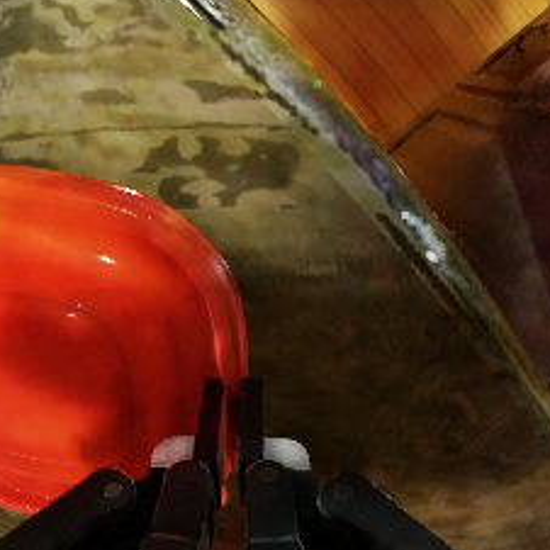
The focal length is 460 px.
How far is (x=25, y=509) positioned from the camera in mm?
171

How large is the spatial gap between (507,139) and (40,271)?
65.6 cm

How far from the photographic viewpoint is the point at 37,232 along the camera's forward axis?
125 mm

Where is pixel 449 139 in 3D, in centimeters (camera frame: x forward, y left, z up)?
(72.2, -29.5, 23.0)

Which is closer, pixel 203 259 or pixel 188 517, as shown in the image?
pixel 188 517

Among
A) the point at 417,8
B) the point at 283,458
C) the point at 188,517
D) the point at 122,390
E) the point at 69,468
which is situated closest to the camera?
the point at 188,517

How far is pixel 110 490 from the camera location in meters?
0.098

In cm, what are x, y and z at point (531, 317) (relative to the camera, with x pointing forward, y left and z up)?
(36.0, -22.5, -3.5)

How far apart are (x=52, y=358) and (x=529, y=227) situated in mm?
462

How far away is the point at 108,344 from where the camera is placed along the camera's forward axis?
0.138 m

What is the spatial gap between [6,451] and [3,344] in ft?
0.194

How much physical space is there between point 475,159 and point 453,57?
51.8 centimetres

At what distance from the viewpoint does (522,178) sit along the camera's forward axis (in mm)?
500

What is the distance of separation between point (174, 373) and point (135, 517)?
0.057 m

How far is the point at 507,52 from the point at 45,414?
1028 millimetres

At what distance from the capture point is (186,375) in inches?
5.93

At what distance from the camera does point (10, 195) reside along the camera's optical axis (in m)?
0.110

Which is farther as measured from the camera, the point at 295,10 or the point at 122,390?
the point at 295,10

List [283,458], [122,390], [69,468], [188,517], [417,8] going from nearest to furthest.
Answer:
1. [188,517]
2. [283,458]
3. [122,390]
4. [69,468]
5. [417,8]

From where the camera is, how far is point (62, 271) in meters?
0.128

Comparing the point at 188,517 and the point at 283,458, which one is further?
the point at 283,458

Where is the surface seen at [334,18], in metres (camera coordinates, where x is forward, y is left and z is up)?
(0.926, -0.139, 0.580)

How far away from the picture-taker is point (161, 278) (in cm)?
13.4
